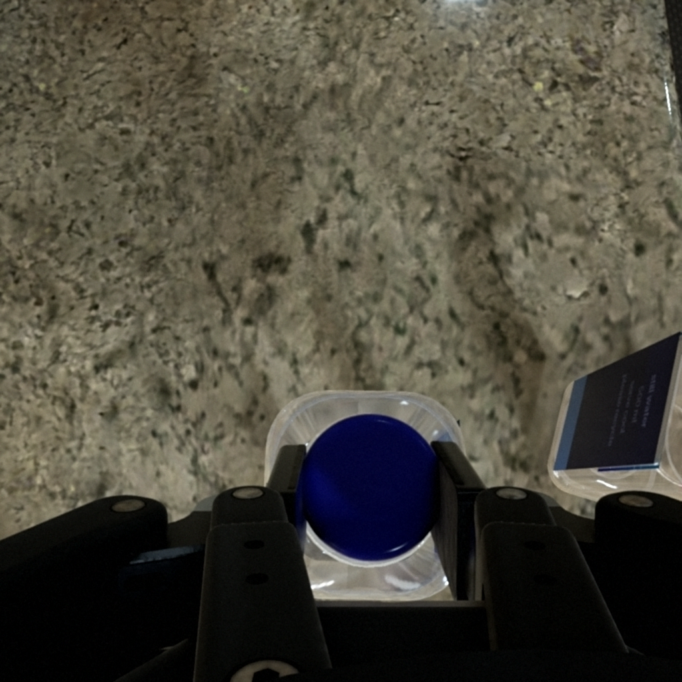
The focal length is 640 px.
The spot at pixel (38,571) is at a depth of 83 mm.
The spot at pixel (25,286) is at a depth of 343 mm.
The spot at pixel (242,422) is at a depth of 326 mm.
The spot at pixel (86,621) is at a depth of 104 mm.
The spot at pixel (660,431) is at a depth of 201 mm.
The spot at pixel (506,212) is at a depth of 348 mm.
